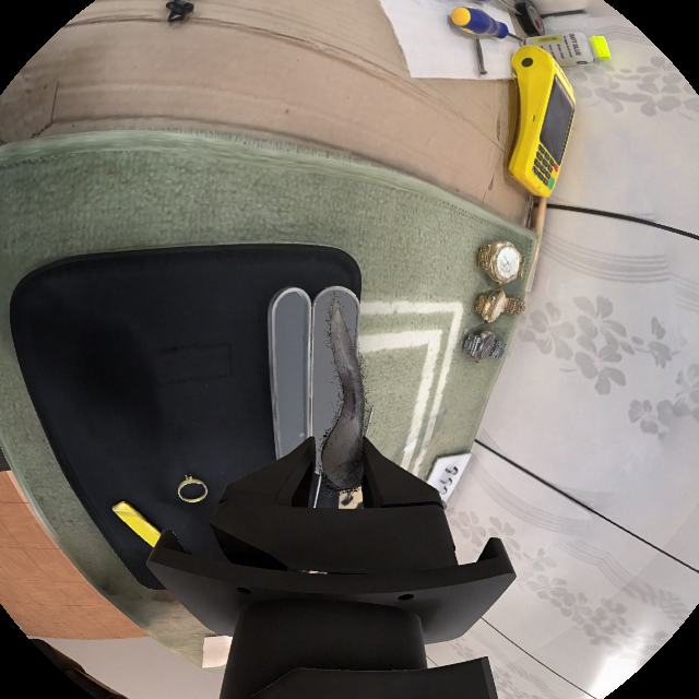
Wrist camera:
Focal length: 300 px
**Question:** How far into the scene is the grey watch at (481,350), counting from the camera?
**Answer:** 0.290 metres.

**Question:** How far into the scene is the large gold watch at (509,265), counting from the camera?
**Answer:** 0.265 metres.

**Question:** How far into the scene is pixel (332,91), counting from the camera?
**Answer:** 0.131 metres.

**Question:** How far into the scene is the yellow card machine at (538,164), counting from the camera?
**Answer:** 0.208 metres.

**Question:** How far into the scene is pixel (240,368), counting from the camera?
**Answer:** 0.170 metres.

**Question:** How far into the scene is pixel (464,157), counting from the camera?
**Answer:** 0.207 metres.

